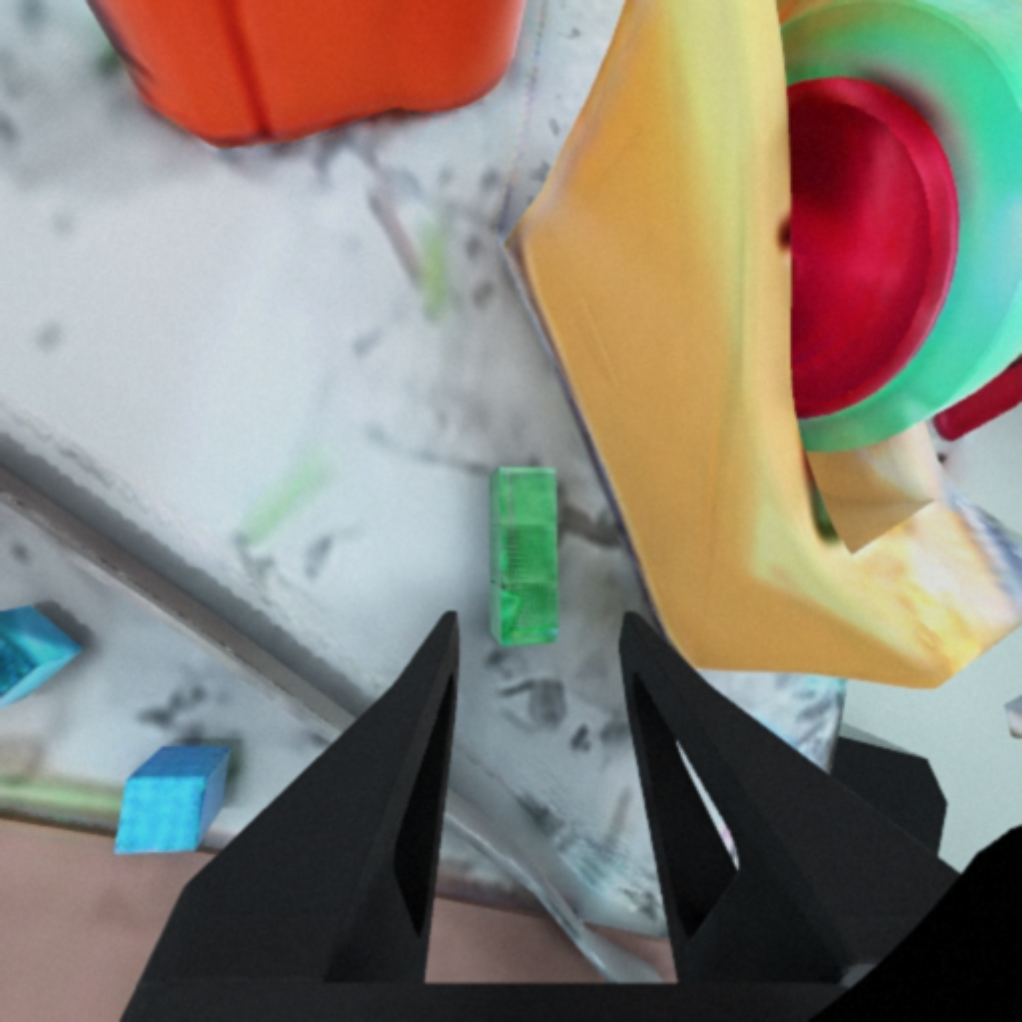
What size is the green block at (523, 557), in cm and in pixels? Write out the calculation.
True size ≈ 6.0 cm
Opposite edges: (523, 467), (523, 644)
Size in pixels = 644 - 467 = 177 px
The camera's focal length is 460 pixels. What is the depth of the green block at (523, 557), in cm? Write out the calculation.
Depth = focal length * true size / size in pixels = 460 * 6.0 / 177 = 15.6 cm
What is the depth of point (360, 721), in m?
0.077
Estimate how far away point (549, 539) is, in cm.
15.8
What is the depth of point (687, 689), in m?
0.086
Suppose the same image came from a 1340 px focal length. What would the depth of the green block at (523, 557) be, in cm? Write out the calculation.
Depth = focal length * true size / size in pixels = 1340 * 6.0 / 177 = 45.4 cm
